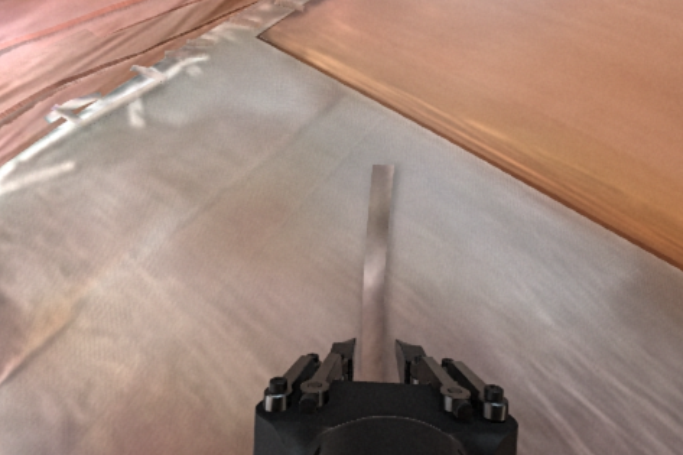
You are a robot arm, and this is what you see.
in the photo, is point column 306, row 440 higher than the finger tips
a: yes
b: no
b: no
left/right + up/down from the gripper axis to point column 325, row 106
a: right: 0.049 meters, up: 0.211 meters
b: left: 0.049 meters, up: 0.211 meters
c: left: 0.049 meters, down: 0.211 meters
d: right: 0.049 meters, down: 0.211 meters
b: left: 0.049 meters, up: 0.211 meters
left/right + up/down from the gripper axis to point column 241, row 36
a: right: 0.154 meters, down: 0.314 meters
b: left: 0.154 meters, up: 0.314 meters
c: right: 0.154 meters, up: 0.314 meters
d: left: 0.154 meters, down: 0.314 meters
b: left: 0.154 meters, up: 0.314 meters
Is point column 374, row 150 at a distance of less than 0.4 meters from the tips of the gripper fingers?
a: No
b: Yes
b: Yes
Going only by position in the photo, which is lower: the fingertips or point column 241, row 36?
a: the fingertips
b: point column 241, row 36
a: the fingertips
